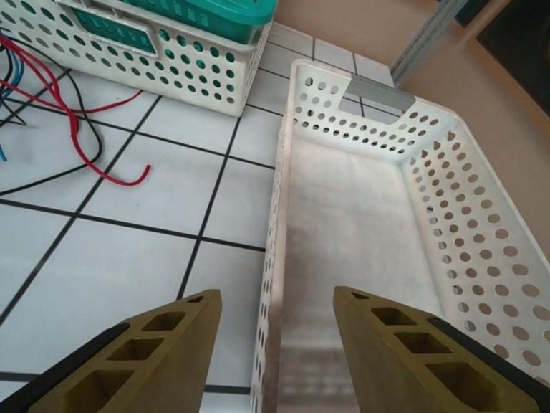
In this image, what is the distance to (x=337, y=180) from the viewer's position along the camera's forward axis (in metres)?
0.227

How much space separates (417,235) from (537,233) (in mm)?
124

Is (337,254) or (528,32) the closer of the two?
(337,254)

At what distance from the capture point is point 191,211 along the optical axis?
0.557 ft

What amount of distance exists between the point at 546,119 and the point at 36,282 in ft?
1.727

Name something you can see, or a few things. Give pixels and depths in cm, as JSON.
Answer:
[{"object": "black cable", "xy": [87, 119], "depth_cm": 17.8}, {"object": "red cable", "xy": [79, 151], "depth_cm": 15.4}]

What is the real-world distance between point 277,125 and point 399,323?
247mm

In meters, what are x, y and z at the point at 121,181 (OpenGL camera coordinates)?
(-0.145, 0.024, -0.166)

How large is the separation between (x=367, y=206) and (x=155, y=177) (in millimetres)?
241

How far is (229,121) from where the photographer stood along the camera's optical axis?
0.231m

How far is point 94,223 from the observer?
14.7 cm

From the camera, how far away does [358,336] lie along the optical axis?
0.064 m

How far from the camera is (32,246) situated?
0.430 ft

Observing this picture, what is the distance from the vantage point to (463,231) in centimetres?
17.8

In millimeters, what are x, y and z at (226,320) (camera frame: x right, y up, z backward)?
(-38, -90, -140)

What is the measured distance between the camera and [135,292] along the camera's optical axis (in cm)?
13.4

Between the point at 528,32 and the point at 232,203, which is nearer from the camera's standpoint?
the point at 232,203
